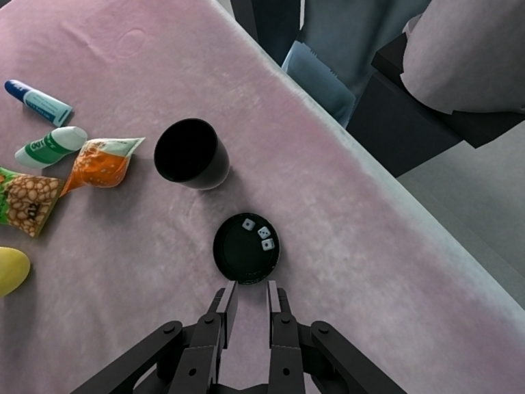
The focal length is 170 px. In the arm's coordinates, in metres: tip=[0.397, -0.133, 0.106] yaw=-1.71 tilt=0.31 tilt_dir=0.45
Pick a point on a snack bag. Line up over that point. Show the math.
Snack bag: pixel (24, 191)
Going straight down, the gripper lands at: (265, 277)
Offset right in the image ≈ -0.400 m
Offset up in the image ≈ 0.119 m
Image right, in the arm's axes = (cos(yaw), sin(yaw)) = (cos(-1.71), sin(-1.71)) = (-0.139, -0.990)
Image up, in the arm's axes = (-sin(yaw), cos(yaw)) = (0.990, -0.139)
Move = offset right × image right + offset up × image up = -0.400 × (-0.139, -0.990) + 0.119 × (0.990, -0.139) = (0.173, 0.379) m
New position = tip + move = (0.397, -0.133) + (0.173, 0.379) = (0.570, 0.246) m
Distance to move = √(0.173² + 0.379²) = 0.417 m
Lined up before the move (within 0.02 m)? 0.417 ≥ 0.02, so no
